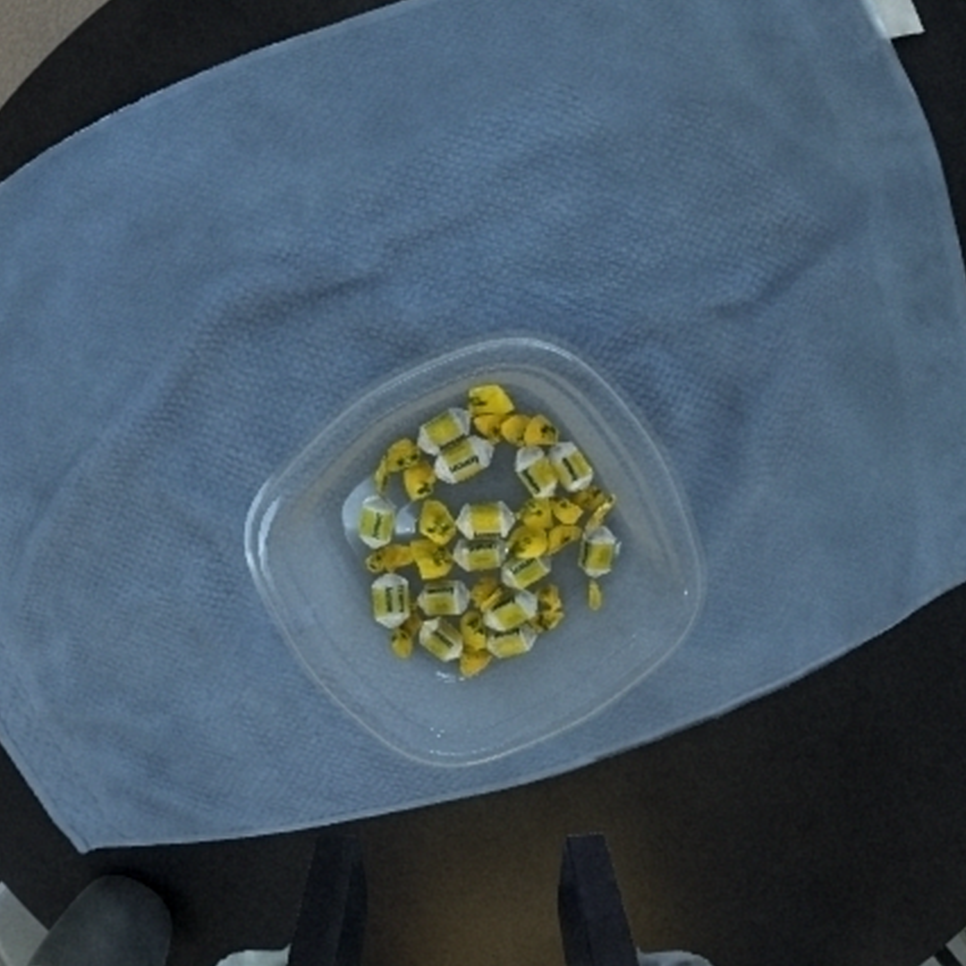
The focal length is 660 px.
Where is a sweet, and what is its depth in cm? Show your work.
Pixel: (527, 543)
Opposite edges: (415, 560), (548, 542)
Apparent size = √((548 - 415)² + (560 - 542)²) = 134 px
Physical size ≈ 6.2 cm
Distance = focal length × physical size / apparent size = 660 × 6.2 / 134 = 30.5 cm
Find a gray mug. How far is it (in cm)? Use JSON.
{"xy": [103, 962], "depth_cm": 26.2}
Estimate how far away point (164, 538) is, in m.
0.309
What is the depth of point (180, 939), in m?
0.354
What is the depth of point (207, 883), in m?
0.344
